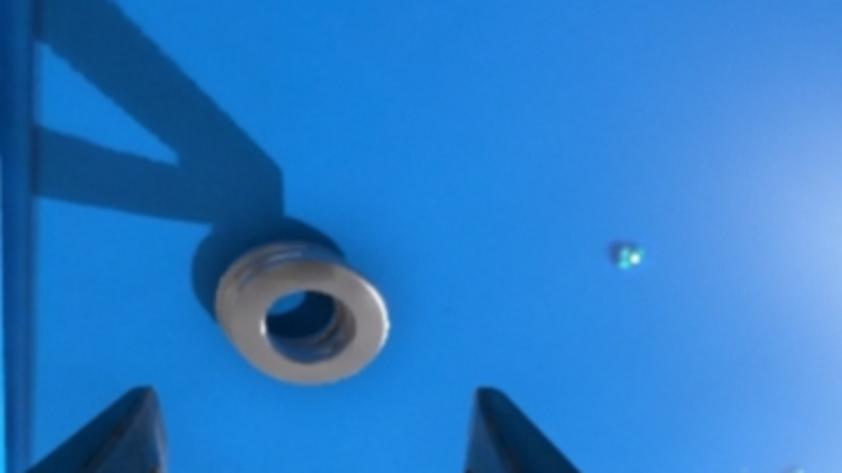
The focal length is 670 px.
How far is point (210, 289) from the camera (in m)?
0.13
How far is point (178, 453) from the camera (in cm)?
16.2
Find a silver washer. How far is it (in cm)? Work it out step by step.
Pixel: (345, 278)
Endpoints: (229, 319), (386, 319)
Span in pixels = 386 - 229 = 157 px
Physical span ≈ 3.0 cm
Depth = focal length * physical span / span in pixels = 670 * 3.0 / 157 = 12.8 cm
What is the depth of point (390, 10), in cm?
10.2
